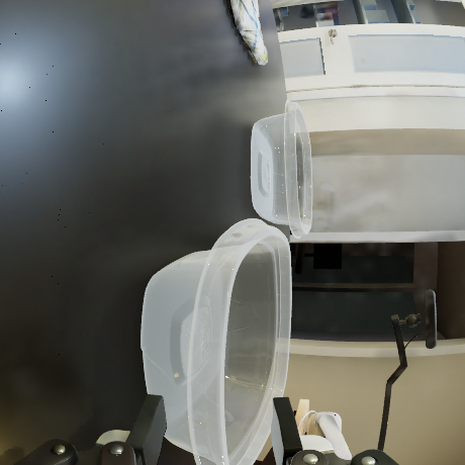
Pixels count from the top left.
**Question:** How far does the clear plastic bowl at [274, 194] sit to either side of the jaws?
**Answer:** right 5.3 cm

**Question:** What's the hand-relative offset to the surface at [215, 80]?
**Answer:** left 1.0 cm / up 21.7 cm / forward 13.8 cm

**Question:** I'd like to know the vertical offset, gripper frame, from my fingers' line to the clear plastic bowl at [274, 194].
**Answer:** up 11.5 cm

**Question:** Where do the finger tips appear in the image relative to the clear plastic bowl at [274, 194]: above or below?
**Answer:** below

